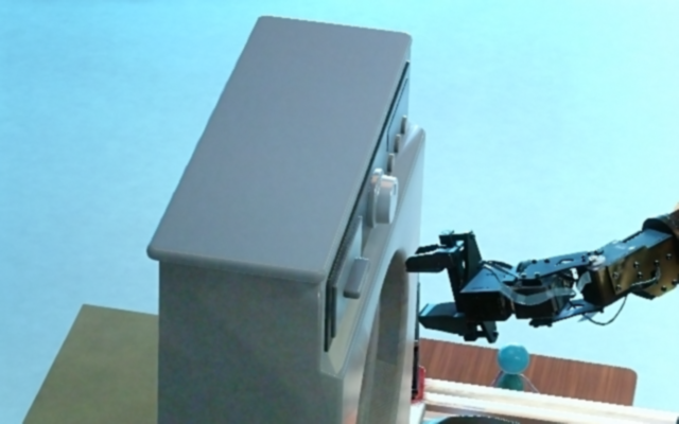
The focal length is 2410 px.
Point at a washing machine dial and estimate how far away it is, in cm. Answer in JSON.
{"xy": [384, 189], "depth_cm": 200.6}
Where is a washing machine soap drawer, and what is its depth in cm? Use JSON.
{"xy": [345, 279], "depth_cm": 191.1}
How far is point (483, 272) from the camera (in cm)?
202.6
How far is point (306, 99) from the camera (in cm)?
205.0
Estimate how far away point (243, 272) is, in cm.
185.7
